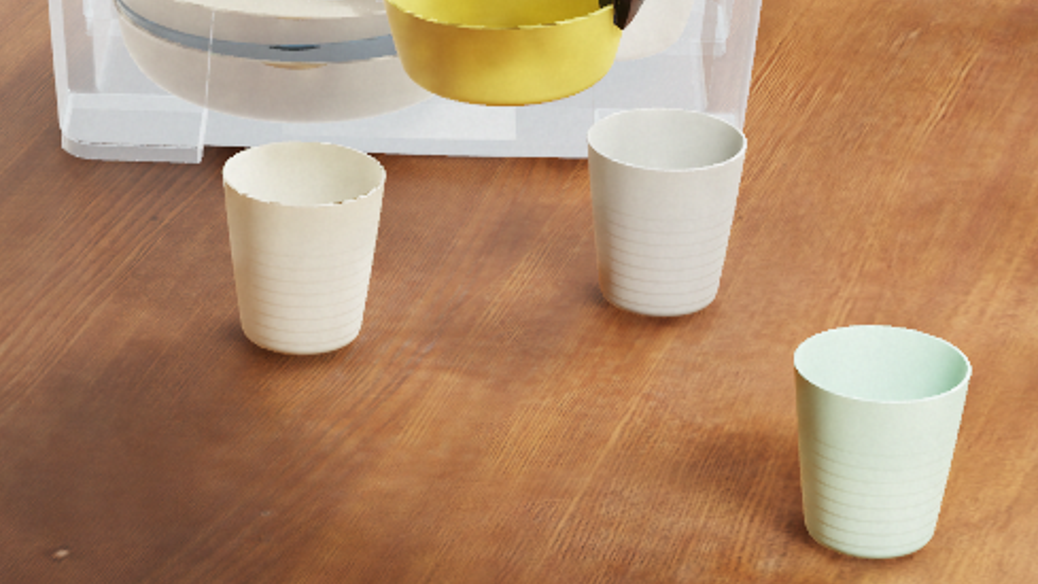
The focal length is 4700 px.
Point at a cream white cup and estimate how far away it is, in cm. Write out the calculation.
Pixel: (325, 255)
Opposite edges: (304, 142), (304, 354)
Size in pixels = 354 - 142 = 212 px
Actual size ~ 10.4 cm
Distance = focal length * actual size / size in pixels = 4700 * 10.4 / 212 = 230.6 cm
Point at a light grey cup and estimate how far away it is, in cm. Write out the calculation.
Pixel: (684, 164)
Opposite edges: (666, 108), (666, 316)
Size in pixels = 316 - 108 = 208 px
Actual size ~ 10.4 cm
Distance = focal length * actual size / size in pixels = 4700 * 10.4 / 208 = 235.0 cm
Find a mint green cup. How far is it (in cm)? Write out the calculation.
Pixel: (903, 400)
Opposite edges: (881, 327), (881, 558)
Size in pixels = 558 - 327 = 231 px
Actual size ~ 10.4 cm
Distance = focal length * actual size / size in pixels = 4700 * 10.4 / 231 = 211.6 cm
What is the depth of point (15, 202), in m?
2.375
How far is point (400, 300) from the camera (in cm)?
228.2
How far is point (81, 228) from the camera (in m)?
2.349
